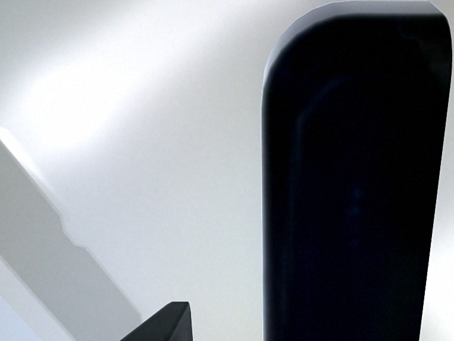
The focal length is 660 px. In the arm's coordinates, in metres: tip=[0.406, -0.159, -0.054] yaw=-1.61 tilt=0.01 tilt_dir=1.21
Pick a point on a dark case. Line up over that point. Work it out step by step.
Dark case: at (344, 149)
Spot straight below the gripper: (347, 264)
Gap right in the picture ~ -0.002 m
Gap up in the picture ~ 0.022 m
Picture right, in the arm's axes = (cos(yaw), sin(yaw)) = (cos(-1.61), sin(-1.61)) = (-0.039, -0.999)
Picture up, in the arm's axes = (-sin(yaw), cos(yaw)) = (0.999, -0.039)
Move = gap right * picture right + gap up * picture up = -0.002 * (-0.039, -0.999) + 0.022 * (0.999, -0.039) = (0.022, 0.001) m
New position = tip + move = (0.406, -0.159) + (0.022, 0.001) = (0.428, -0.158) m
Length of the move = sqrt(0.022**2 + 0.001**2) = 0.022 m
Lined up already (within 0.02 m)? 0.022 >= 0.02, so no
